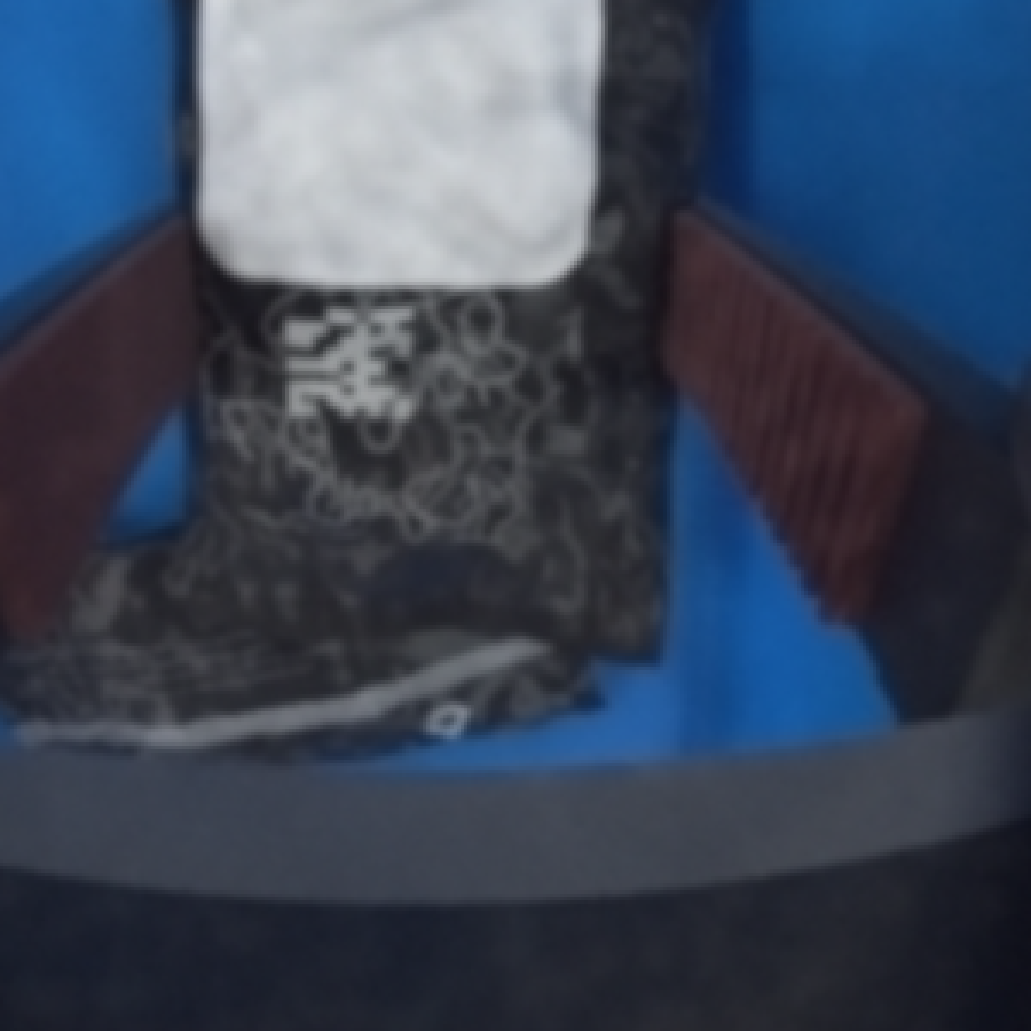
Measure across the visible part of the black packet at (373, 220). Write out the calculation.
True size ~ 6.6 cm
Edge pixels: (175, 203), (673, 248)
Size in the image = sqrt((673 - 175)**2 + (248 - 203)**2) = 500 px
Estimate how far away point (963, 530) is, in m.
0.048
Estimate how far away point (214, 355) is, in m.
0.108
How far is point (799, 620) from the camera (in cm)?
13.9
